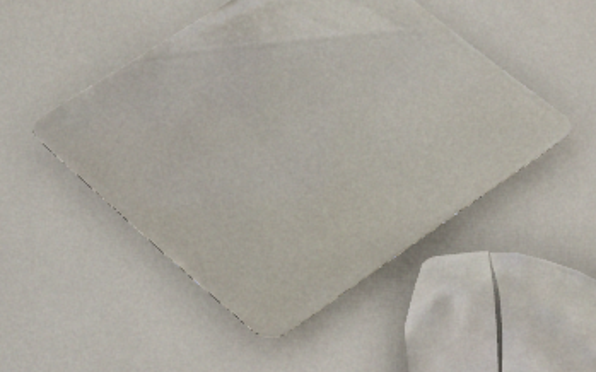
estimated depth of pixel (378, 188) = 29.7 centimetres.
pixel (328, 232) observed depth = 29.3 centimetres.
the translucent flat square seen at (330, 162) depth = 30.0 centimetres.
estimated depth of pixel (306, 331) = 28.7 centimetres.
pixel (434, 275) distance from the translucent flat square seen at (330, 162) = 2.9 centimetres.
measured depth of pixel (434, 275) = 27.6 centimetres.
